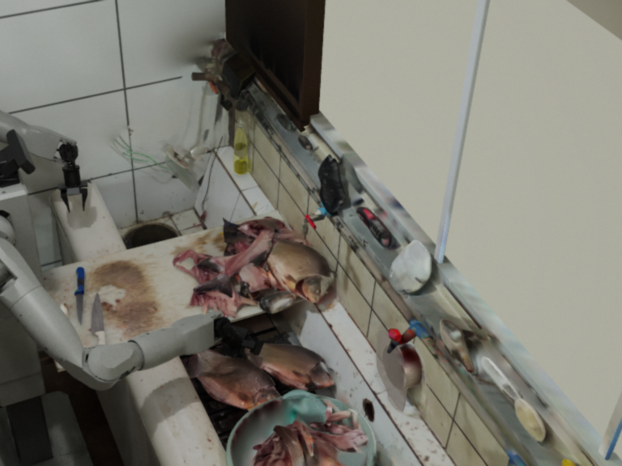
The brown whole fish at [308, 261] appears at a camera distance of 3.40 metres.
The depth of the fish remains at [263, 238] is 3.57 metres.
The surface at [458, 356] appears at a camera distance of 2.54 metres.
Seen from the camera, of the surface at [3, 410] and the surface at [313, 71] the further one is the surface at [3, 410].
In camera coordinates, the surface at [313, 68] has a depth of 3.18 metres.
